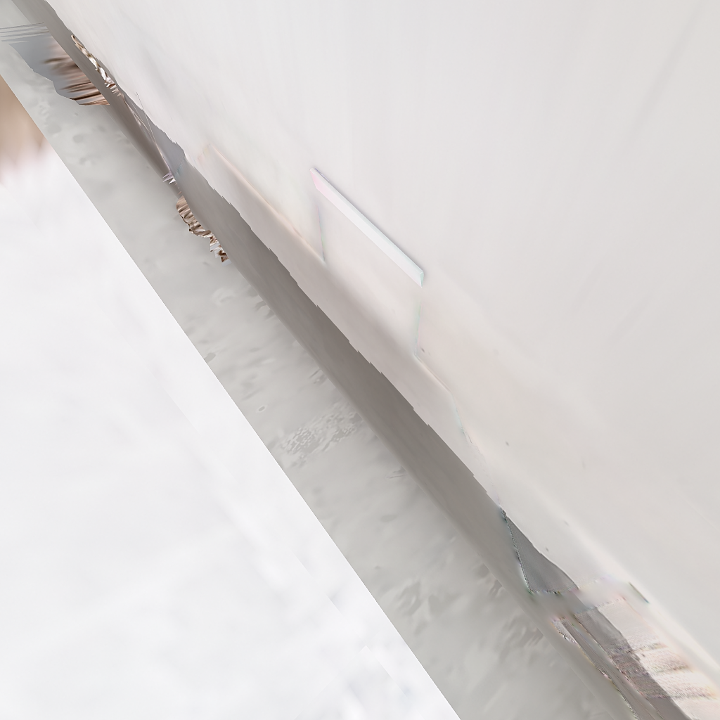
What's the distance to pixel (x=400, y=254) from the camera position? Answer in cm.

67.3

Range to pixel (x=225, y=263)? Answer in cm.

164.1

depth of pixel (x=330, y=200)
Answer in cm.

77.4

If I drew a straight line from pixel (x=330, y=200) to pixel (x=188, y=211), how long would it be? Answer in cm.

112.7

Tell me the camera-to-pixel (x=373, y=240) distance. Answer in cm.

72.5

